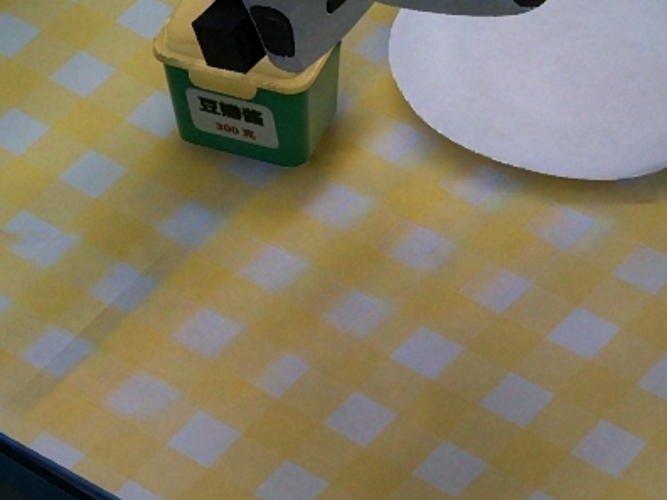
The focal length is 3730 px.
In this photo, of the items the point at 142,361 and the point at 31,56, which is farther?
the point at 31,56

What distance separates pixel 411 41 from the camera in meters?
1.972

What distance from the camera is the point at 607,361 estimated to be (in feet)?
5.994

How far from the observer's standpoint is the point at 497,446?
179.0 cm

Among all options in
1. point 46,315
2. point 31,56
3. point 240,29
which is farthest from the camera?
point 31,56

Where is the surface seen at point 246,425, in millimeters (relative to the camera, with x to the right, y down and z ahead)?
(-42, 85, 1806)

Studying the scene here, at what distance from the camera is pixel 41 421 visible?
1812 millimetres

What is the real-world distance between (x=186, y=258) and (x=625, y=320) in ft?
0.738

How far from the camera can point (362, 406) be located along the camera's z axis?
1.812m

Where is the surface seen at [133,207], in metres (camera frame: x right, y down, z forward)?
(-0.102, -0.022, 1.916)

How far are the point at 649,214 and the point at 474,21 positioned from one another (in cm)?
16.9

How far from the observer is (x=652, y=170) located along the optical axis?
1.897 meters

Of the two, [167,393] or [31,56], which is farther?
[31,56]

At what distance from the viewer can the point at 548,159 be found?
1.917 m

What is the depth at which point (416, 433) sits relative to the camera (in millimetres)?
1798

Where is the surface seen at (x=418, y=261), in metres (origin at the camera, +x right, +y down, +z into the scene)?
(0.043, 0.006, 1.880)

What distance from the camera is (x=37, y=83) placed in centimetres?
198.5

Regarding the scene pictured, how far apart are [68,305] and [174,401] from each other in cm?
8.7

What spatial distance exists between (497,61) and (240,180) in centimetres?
15.8

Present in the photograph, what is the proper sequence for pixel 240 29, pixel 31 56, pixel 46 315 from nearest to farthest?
1. pixel 240 29
2. pixel 46 315
3. pixel 31 56

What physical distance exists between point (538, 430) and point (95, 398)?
0.217 meters

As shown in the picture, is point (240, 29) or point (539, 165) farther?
point (539, 165)

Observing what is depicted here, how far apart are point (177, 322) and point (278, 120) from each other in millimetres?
123
